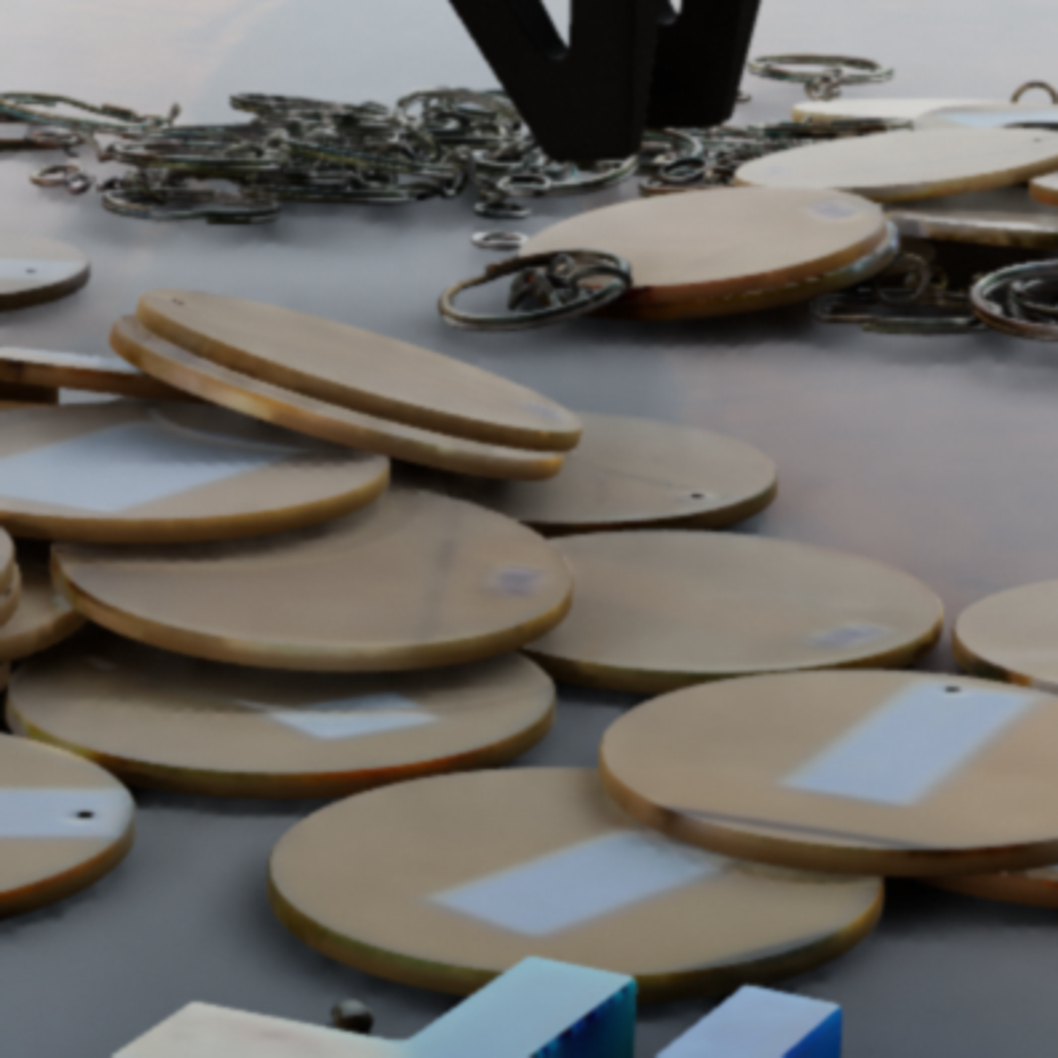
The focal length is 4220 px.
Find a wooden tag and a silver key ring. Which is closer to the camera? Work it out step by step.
Wooden tag: at (337, 380), depth ≈ 44.4 cm
Silver key ring: at (602, 260), depth ≈ 56.7 cm
Compare the depths: 44.4 < 56.7
Answer: wooden tag
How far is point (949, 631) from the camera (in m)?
0.431
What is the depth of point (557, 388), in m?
0.527
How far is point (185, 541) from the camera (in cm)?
41.0
